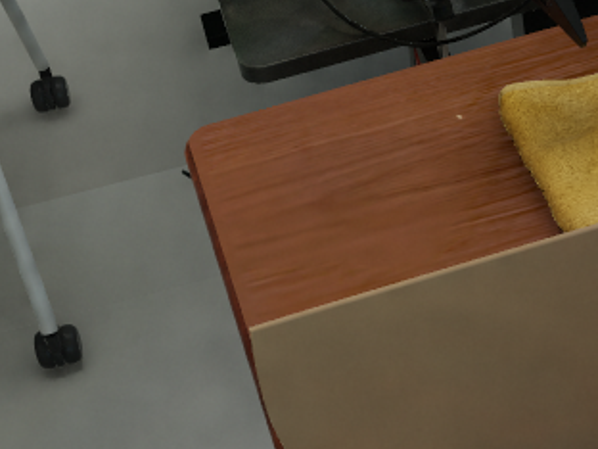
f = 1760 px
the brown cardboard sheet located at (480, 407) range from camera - 39.9 inches
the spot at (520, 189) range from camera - 46.1 inches
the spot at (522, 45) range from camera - 51.0 inches
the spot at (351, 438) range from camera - 40.0 inches
